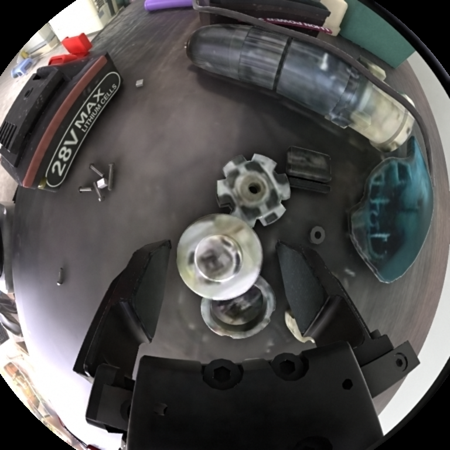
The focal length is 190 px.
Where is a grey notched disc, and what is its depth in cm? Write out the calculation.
Position in the image: (237, 194)
Edge pixels: (221, 170), (283, 206)
Size in the image = √((283 − 221)² + (206 − 170)²) = 72 px
True size ≈ 4.0 cm
Distance from the camera = focal length × true size ÷ size in the image = 190 × 4.0 ÷ 72 = 10.6 cm
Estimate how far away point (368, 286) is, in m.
0.108
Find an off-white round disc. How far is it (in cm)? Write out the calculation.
Position in the image: (231, 259)
Edge pixels: (176, 256), (263, 256)
Size in the image = 263 − 176 = 87 px
True size ≈ 4.3 cm
Distance from the camera = focal length × true size ÷ size in the image = 190 × 4.3 ÷ 87 = 9.4 cm
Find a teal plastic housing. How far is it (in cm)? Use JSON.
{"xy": [394, 241], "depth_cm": 8.6}
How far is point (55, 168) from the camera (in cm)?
8.5
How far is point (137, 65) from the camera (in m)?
0.106
